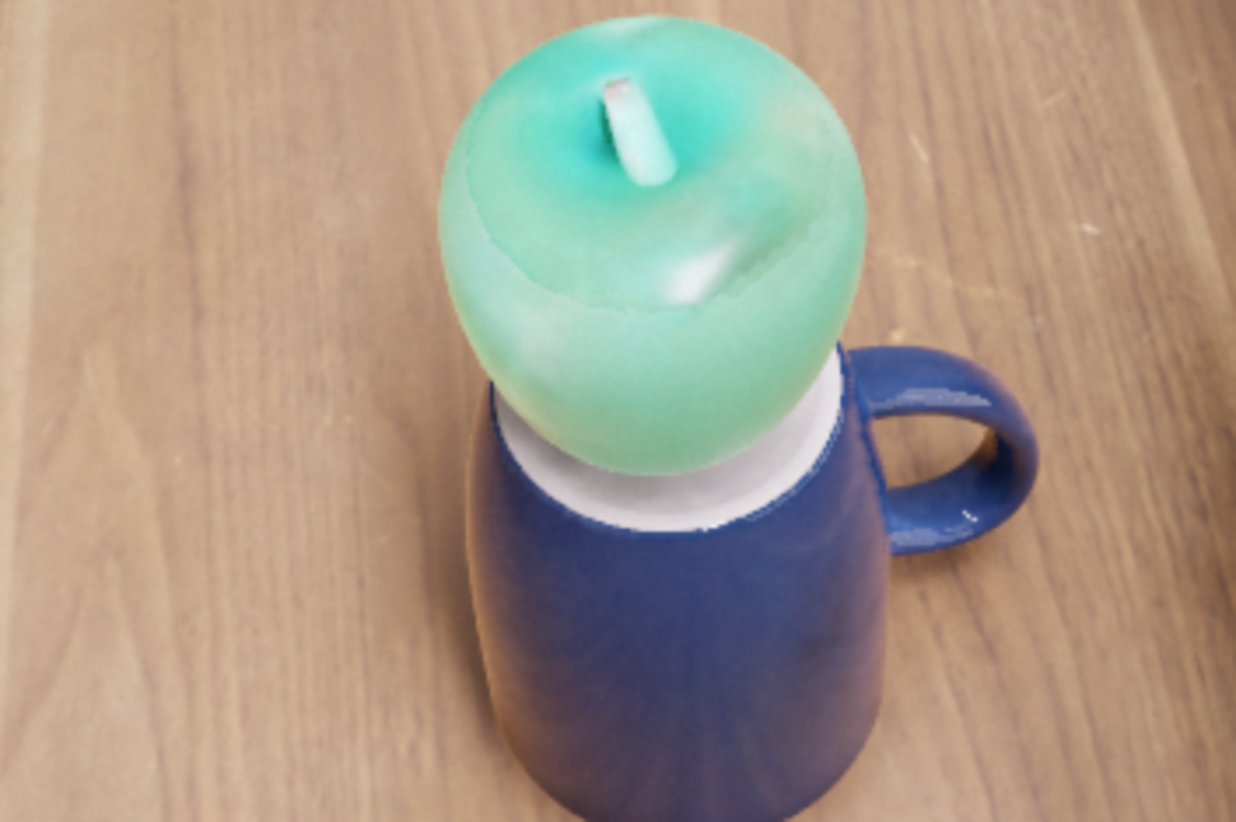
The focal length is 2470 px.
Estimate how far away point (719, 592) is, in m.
0.429
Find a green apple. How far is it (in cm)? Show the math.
Position in the image: (712, 236)
Endpoints: (497, 80), (808, 391)
Apparent span = √((808 - 497)² + (391 - 80)²) = 440 px
Actual span ≈ 7.0 cm
Depth = focal length × actual span / apparent span = 2470 × 7.0 / 440 = 39.3 cm
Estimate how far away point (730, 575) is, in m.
0.427
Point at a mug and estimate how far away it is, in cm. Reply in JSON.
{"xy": [635, 704], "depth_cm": 45.1}
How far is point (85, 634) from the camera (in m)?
0.534
